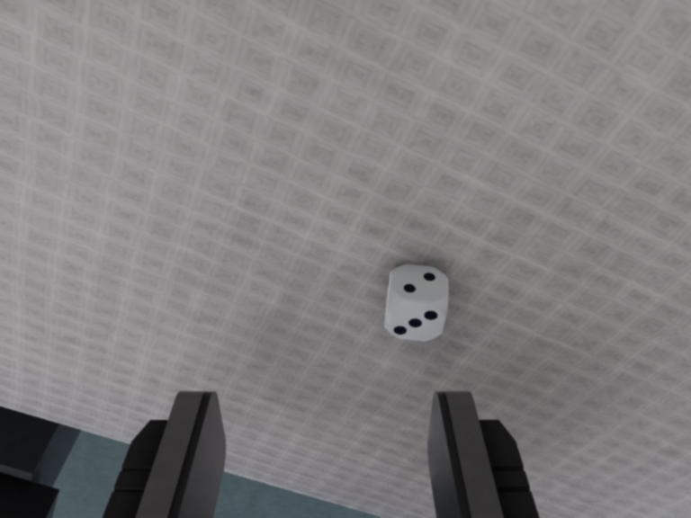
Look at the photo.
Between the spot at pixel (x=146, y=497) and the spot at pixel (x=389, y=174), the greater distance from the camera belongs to the spot at pixel (x=389, y=174).
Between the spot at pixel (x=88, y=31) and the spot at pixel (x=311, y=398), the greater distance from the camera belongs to the spot at pixel (x=311, y=398).
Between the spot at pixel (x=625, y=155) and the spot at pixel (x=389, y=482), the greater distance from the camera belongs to the spot at pixel (x=389, y=482).
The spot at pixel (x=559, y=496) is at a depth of 25.6 centimetres.
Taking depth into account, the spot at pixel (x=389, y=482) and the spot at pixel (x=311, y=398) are 6.9 centimetres apart.
